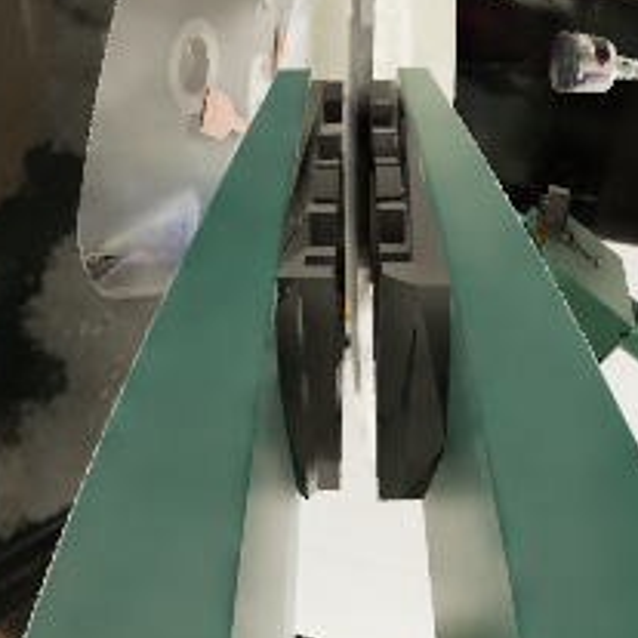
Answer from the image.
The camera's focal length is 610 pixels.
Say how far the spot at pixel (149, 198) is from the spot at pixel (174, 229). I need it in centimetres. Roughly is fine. Best guess: 5 cm.
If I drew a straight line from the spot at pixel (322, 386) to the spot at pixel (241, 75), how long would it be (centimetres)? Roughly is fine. I'd say 60 cm.
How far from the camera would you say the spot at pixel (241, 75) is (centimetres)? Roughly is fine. It's about 59 cm away.
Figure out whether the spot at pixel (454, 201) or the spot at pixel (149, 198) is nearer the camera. Pretty sure it's the spot at pixel (454, 201).
